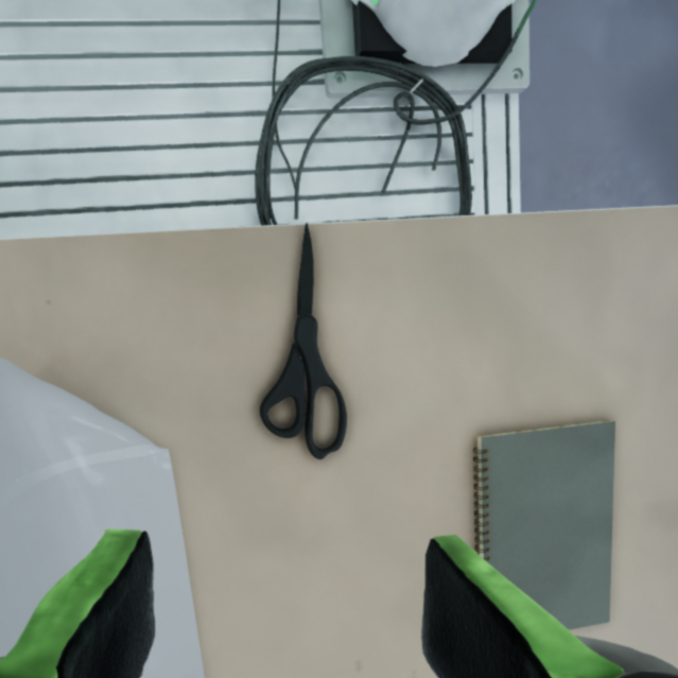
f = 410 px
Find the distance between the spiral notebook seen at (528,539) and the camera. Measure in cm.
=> Its depth is about 39.6cm.
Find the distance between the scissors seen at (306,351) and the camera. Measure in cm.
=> Its depth is about 34.2cm.
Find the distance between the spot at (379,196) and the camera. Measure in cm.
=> Its depth is about 52.8cm.
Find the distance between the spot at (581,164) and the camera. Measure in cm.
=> Its depth is about 156.2cm.
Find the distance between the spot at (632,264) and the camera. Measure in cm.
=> Its depth is about 44.6cm.
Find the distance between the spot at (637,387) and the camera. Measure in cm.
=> Its depth is about 44.5cm.
